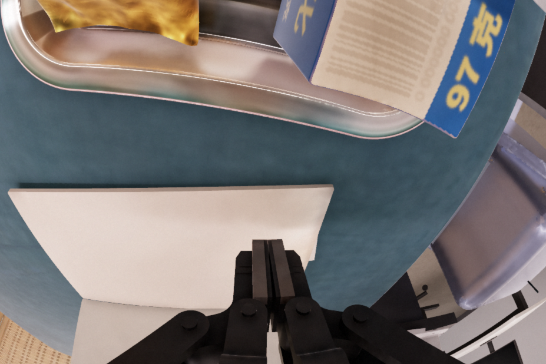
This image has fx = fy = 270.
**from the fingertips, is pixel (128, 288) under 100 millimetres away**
No.

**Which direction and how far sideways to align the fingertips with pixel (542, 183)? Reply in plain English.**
The left/right displacement of pixel (542, 183) relative to the tool tip is 0.387 metres to the right.

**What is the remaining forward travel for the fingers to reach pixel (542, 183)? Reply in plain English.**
Depth-wise, along the approach, pixel (542, 183) lies in front of the fingers by 0.087 metres.

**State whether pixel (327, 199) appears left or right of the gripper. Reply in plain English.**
To line up with pixel (327, 199), the gripper must shift right.

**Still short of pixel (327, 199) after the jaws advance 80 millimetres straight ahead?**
No.

